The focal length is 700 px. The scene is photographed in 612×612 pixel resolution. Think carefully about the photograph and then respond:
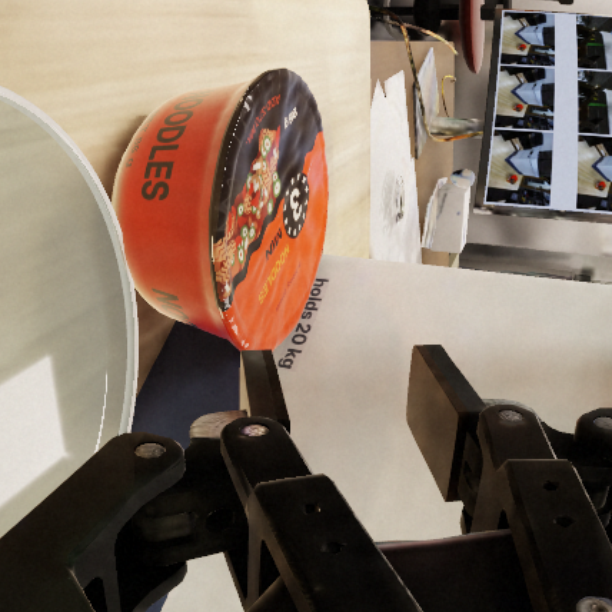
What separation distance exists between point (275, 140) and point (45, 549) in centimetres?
26.0

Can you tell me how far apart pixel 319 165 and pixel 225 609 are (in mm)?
236

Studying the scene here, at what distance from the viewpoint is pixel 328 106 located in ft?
2.045

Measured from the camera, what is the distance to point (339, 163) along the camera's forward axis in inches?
26.56

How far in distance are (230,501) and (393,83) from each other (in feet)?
3.392

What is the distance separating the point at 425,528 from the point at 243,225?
0.156 m

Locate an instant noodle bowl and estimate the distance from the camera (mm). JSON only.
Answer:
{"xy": [195, 238], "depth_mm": 289}

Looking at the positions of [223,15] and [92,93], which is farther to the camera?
[223,15]

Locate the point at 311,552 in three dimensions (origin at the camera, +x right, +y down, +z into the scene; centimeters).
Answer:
(0.1, 3.1, 8.5)

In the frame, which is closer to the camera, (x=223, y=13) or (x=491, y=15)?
(x=223, y=13)

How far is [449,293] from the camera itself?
384 mm

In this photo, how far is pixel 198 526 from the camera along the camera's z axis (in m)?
0.117

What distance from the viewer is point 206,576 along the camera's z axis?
303 millimetres

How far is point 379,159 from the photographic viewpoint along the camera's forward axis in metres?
1.010

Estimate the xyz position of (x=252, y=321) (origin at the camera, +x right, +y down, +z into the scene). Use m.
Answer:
(-0.025, 0.007, 0.325)

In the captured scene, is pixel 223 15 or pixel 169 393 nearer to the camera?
pixel 169 393

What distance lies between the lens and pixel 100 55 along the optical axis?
30.5 centimetres

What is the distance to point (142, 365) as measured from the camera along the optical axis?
0.381m
